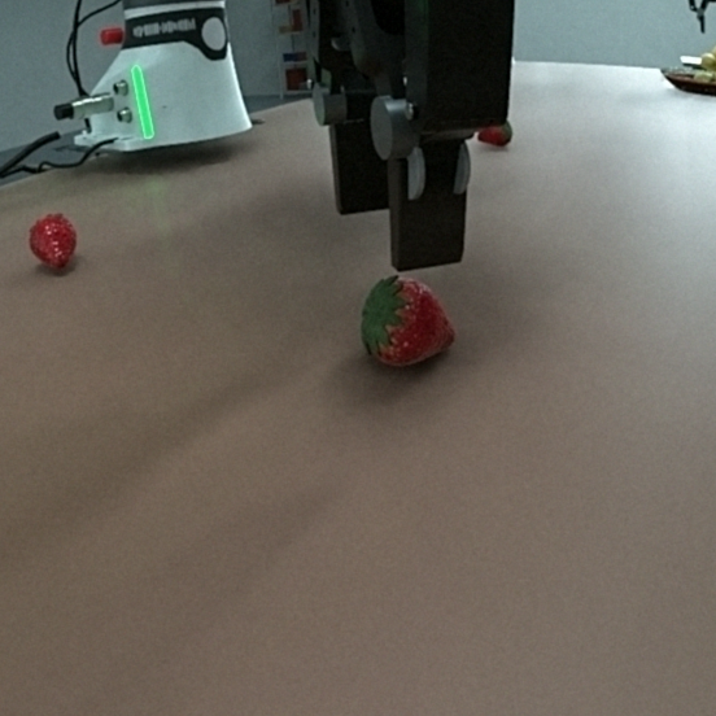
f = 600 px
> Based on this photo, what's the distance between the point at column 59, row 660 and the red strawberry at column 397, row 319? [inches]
6.1
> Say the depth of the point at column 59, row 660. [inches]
4.7
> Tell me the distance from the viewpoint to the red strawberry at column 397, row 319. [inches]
8.5
